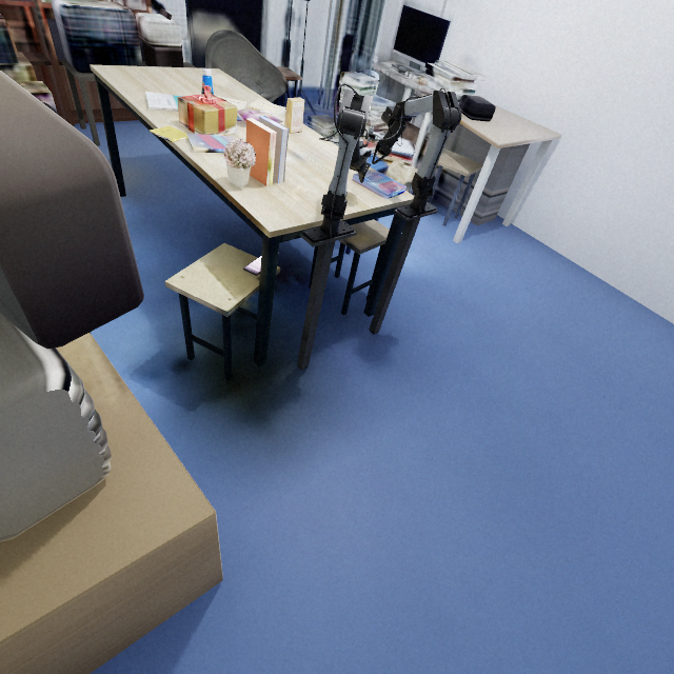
d(the potted pink flower at (240, 178), the stool at (206, 282)): 0.44 metres
point-to-point distance the gift box at (191, 108)–the blue book at (388, 189): 0.99 metres
pixel (349, 283) camera distance: 2.22 metres
the tan rectangular block at (296, 124) distance from lens: 2.19 metres
the stool at (206, 282) distance from viewpoint: 1.66 metres
the gift box at (191, 108) distance to camera: 1.89 metres
estimated depth of the blue book at (388, 189): 1.85 metres
the potted pink flower at (240, 178) camera distance: 1.62 metres
